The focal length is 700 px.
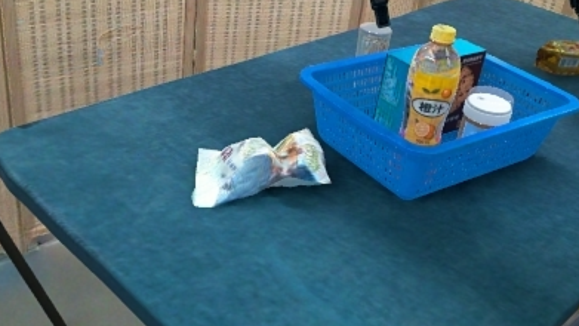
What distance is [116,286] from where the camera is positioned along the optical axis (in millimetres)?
768

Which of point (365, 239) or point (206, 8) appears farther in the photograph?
point (206, 8)

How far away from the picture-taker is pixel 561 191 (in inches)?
40.94

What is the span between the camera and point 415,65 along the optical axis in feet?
3.049

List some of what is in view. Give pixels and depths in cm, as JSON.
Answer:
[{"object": "basket", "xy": [410, 178], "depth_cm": 93.0}, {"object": "drink bottle", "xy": [437, 76], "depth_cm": 91.5}, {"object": "white snack bag", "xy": [304, 168], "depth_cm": 91.0}]

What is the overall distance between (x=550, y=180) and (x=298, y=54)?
20.80 inches

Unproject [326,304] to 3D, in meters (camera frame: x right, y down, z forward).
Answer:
(0.040, 0.153, 0.772)

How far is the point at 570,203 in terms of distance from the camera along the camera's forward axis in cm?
101.5

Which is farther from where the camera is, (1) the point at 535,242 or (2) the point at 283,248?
(1) the point at 535,242

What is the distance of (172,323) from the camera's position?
717mm

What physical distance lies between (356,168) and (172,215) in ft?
0.958

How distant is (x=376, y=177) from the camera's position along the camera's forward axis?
987 mm

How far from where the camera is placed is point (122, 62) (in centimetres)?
177.9

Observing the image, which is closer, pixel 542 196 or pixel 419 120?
pixel 419 120

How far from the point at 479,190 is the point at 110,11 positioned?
3.472ft

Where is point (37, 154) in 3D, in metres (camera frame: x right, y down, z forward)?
(-0.347, -0.011, 0.949)

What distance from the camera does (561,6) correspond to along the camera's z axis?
2.100m

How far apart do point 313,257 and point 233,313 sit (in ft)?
0.455
